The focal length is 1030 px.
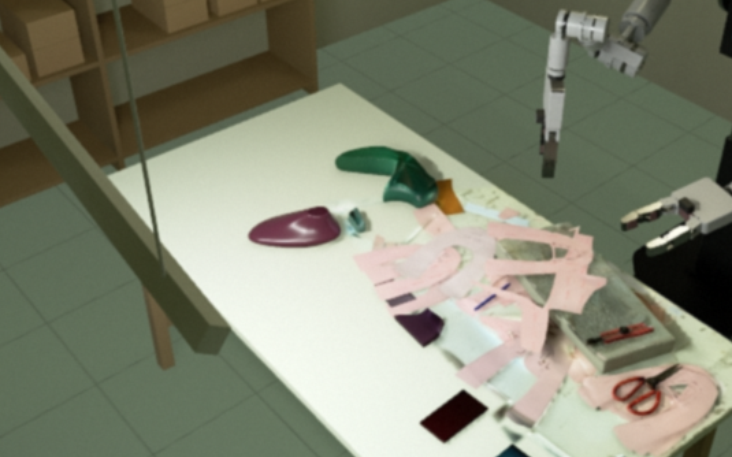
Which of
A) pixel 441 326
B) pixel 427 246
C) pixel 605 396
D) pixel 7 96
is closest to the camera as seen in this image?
pixel 7 96

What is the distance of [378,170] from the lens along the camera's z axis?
3023 millimetres

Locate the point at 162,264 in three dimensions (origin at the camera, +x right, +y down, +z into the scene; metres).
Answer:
(-0.265, 0.047, 1.336)

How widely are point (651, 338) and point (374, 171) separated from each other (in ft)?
3.255

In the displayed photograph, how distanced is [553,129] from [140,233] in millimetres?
1644

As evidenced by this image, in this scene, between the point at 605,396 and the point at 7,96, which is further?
the point at 605,396

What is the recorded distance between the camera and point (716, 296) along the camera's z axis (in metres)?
3.310

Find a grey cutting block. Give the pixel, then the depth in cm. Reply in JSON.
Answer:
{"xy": [602, 303], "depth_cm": 249.9}

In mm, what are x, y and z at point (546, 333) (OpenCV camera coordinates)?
(435, 252, 2484)

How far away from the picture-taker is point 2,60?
1.815 metres

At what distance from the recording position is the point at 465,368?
2399 mm

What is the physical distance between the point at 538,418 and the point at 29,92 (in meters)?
1.270

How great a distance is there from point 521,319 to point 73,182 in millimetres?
1246

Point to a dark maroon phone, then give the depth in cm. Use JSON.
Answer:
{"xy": [456, 419], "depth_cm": 227.0}

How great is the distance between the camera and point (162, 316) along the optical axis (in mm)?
3318

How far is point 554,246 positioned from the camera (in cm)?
266.5

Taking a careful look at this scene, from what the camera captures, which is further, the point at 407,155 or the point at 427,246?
the point at 407,155

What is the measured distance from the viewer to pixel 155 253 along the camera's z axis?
1.383 metres

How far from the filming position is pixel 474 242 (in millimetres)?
2758
